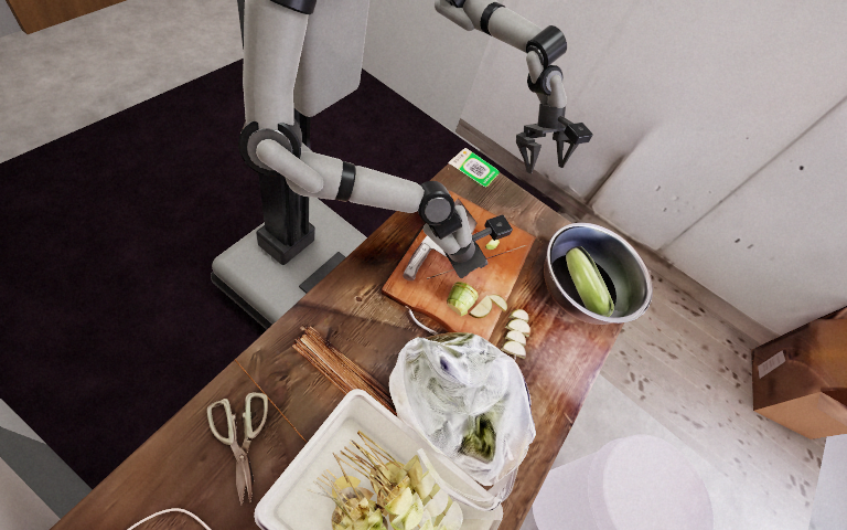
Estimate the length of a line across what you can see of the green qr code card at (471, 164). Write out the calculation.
Real size ~ 12.6 cm
Edges: (456, 154), (493, 179)
Size in pixels = sqrt((493 - 456)**2 + (179 - 154)**2) = 45 px
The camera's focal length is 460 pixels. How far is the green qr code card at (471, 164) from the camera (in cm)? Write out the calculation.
Distance from the camera = focal length * real size / size in pixels = 460 * 12.6 / 45 = 128.8 cm
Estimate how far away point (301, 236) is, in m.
1.565
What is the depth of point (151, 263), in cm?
168.6
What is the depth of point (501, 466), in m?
0.774
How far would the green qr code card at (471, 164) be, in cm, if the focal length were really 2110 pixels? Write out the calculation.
Distance from the camera = focal length * real size / size in pixels = 2110 * 12.6 / 45 = 590.8 cm
